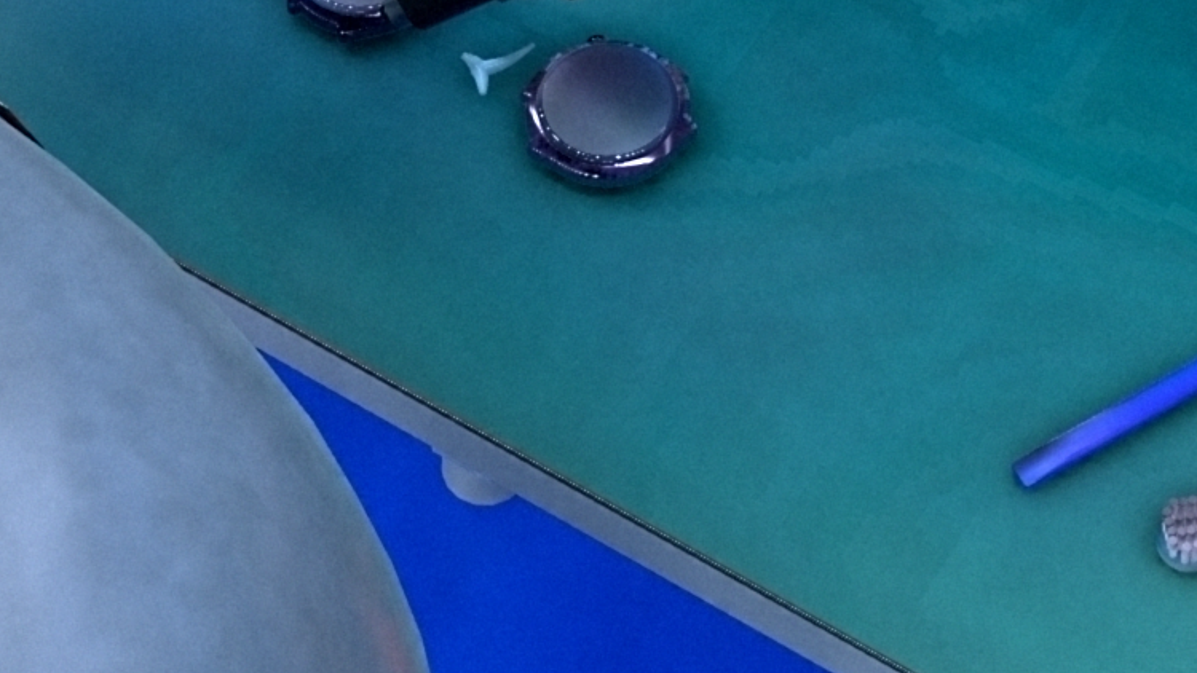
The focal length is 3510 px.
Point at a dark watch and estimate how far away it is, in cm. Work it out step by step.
Location: (608, 107)
Edge pixels: (525, 122), (689, 99)
Apparent span = √((689 - 525)² + (122 - 99)²) = 166 px
Actual span ≈ 4.8 cm
Depth = focal length × actual span / apparent span = 3510 × 4.8 / 166 = 101.5 cm
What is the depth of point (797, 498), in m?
0.959
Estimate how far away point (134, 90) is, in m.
1.032
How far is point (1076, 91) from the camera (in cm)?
102.5
